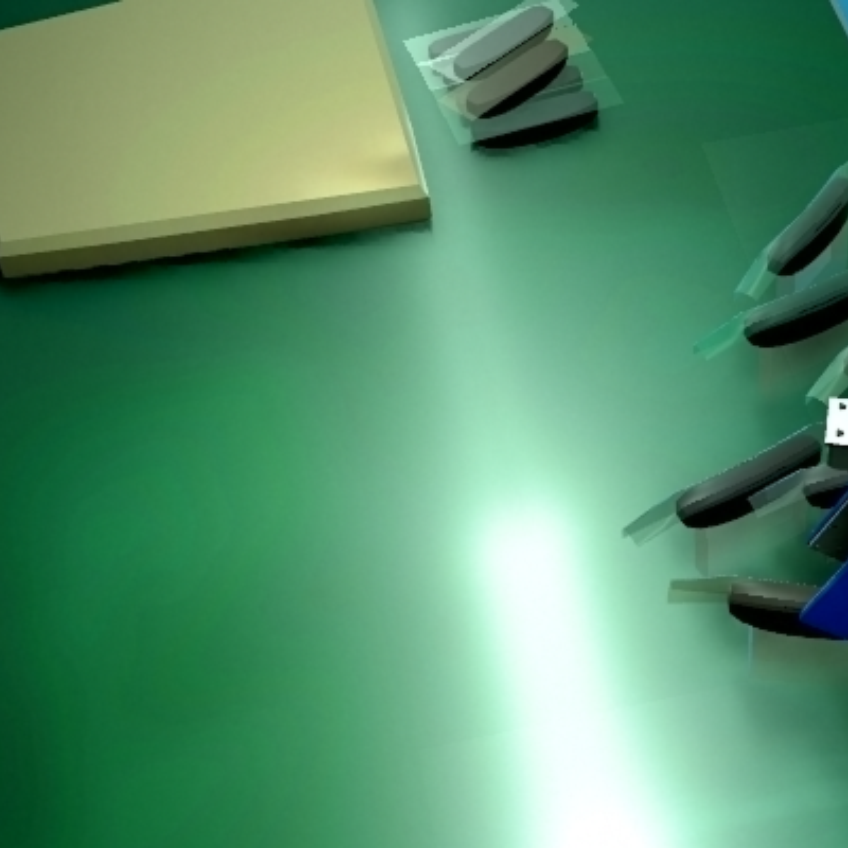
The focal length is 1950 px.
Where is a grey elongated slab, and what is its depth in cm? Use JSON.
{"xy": [556, 107], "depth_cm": 126.3}
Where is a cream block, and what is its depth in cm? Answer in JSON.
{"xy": [87, 92], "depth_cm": 127.4}
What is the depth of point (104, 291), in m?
1.192
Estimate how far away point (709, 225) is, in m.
1.209
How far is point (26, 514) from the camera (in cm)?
107.5
